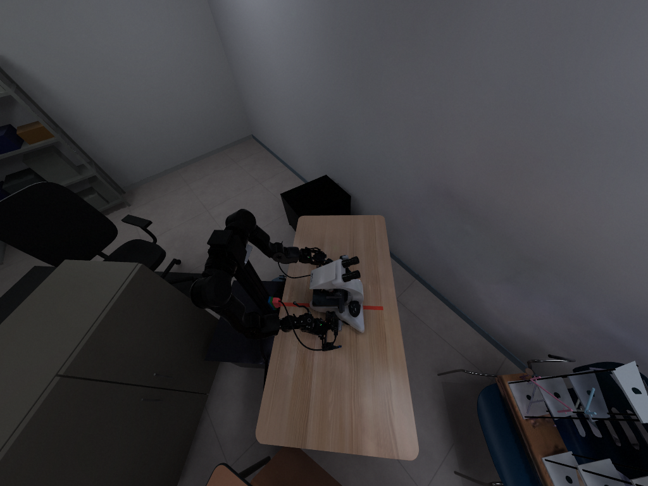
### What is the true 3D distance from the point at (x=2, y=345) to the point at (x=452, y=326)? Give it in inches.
Approximately 95.0 inches

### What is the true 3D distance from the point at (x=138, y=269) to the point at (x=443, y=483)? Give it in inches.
Approximately 77.2 inches

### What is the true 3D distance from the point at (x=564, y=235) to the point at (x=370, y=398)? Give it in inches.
Approximately 42.6 inches

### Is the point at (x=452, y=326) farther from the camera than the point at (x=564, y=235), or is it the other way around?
The point at (x=452, y=326)

